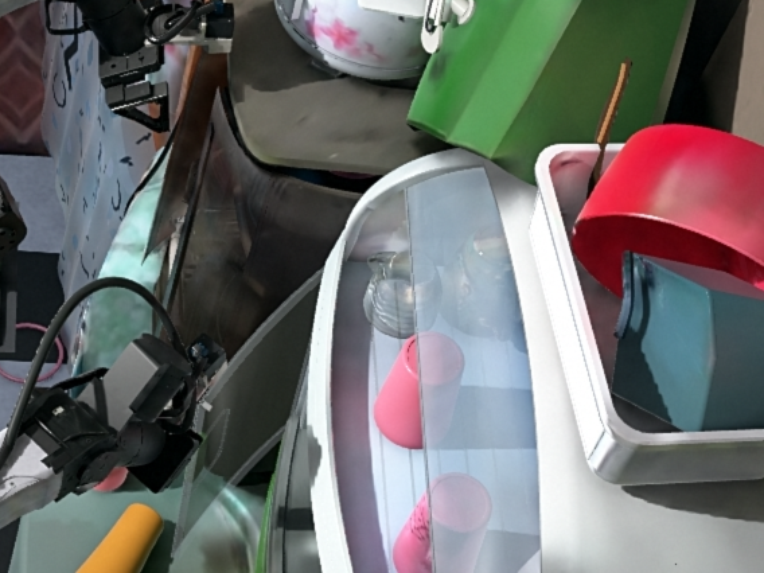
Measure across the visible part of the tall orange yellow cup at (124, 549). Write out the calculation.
Real size ≈ 5.8 cm
Edges: (107, 535), (143, 564)
Size in the image = √((143 - 107)² + (564 - 535)²) = 46 px
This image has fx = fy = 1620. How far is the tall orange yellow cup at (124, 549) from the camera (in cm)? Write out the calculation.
Depth = focal length × real size / size in the image = 1620 × 5.8 / 46 = 204.3 cm
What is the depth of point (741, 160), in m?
1.293
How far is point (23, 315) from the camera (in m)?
3.273
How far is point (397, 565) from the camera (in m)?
1.498
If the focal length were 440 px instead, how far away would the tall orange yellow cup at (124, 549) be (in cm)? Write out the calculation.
Depth = focal length × real size / size in the image = 440 × 5.8 / 46 = 55.5 cm
